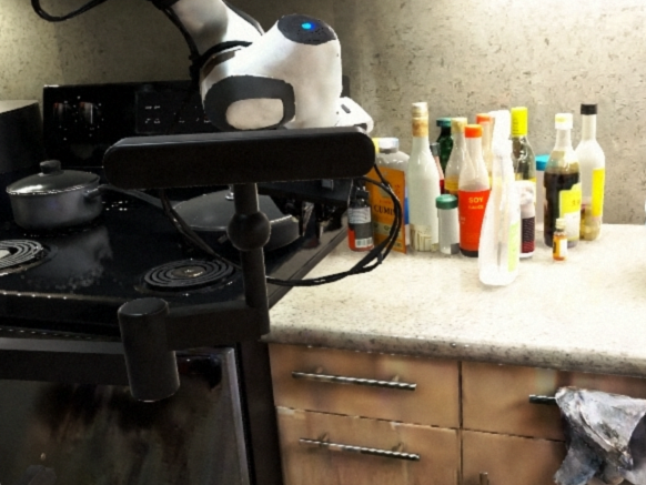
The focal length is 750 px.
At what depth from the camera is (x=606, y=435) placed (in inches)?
39.57

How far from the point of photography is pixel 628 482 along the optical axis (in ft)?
3.59

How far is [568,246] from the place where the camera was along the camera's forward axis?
4.665 feet

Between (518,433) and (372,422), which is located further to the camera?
(372,422)

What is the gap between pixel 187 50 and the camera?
1.77m

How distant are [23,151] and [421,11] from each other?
0.99 metres

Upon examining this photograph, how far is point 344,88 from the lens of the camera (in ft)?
5.14

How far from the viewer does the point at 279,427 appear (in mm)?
1284

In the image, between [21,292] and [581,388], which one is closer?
[581,388]

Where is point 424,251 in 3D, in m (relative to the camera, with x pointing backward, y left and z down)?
(-1.467, -0.199, 0.017)

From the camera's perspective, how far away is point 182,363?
1.12 m

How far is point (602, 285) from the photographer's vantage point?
48.68 inches

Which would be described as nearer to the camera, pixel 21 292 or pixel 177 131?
pixel 21 292

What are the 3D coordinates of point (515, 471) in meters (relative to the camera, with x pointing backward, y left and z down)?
(-1.153, -0.297, 0.353)

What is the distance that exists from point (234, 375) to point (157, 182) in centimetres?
70.7

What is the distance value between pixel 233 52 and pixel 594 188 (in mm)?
815

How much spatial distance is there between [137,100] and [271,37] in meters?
0.90
